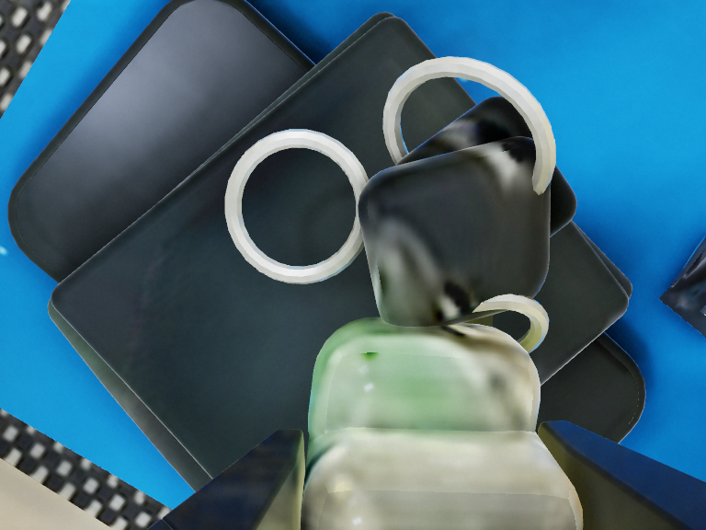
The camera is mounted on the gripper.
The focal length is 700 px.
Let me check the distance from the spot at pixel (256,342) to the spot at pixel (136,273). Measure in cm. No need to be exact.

3cm.

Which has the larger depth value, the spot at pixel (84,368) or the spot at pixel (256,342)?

The spot at pixel (84,368).

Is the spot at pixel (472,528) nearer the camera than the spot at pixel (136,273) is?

Yes.

